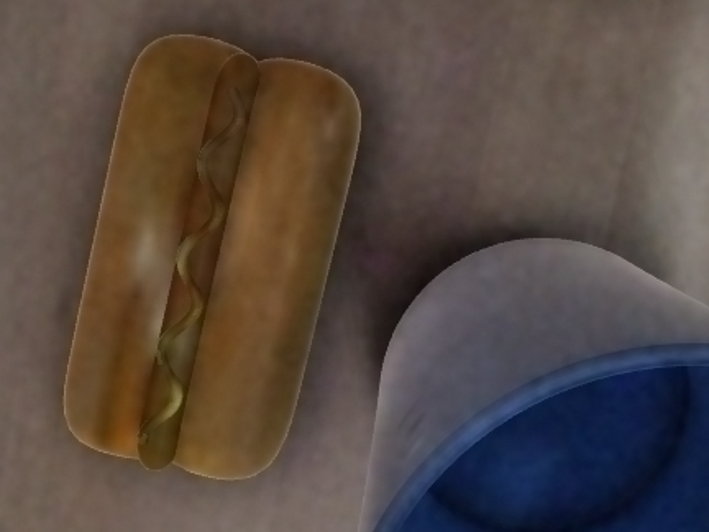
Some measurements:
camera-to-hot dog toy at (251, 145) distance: 15.3 centimeters
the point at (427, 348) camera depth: 12.8 centimeters
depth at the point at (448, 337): 12.3 centimeters
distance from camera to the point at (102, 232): 16.1 centimeters
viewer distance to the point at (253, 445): 16.6 centimeters
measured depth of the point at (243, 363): 16.1 centimeters
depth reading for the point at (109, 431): 16.7 centimeters
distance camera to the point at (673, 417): 18.1 centimeters
